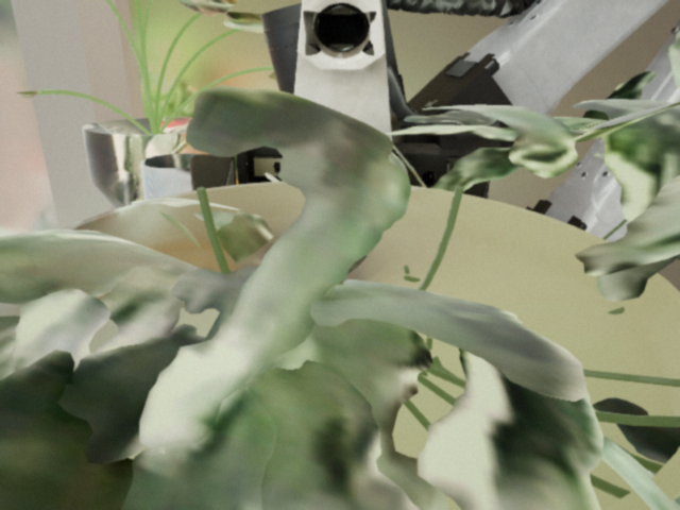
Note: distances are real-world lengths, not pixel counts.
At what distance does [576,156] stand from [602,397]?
0.152 feet

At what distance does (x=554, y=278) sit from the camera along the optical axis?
0.149m

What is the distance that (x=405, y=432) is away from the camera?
0.298ft

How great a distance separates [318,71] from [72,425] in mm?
201

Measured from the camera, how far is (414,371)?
79 mm

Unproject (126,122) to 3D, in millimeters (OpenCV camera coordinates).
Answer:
(-368, -229, 908)

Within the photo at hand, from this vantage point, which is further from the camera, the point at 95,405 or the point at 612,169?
the point at 612,169

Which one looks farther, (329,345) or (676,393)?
(676,393)

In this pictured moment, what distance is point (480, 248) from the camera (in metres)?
0.169

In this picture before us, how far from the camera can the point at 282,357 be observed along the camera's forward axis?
68mm

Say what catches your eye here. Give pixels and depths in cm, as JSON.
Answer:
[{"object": "broad leaf plant", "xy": [130, 146], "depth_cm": 76.2}]

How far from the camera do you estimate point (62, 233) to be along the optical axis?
0.371 feet

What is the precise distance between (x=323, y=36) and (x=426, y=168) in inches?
2.84

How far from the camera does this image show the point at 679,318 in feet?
0.356

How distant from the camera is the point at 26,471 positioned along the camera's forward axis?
0.167 feet

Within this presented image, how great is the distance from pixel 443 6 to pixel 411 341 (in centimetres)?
29.0

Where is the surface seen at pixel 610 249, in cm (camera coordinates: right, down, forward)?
(4.1, -0.1, 8.0)

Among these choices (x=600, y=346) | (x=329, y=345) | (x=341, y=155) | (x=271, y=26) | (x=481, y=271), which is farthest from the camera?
(x=271, y=26)
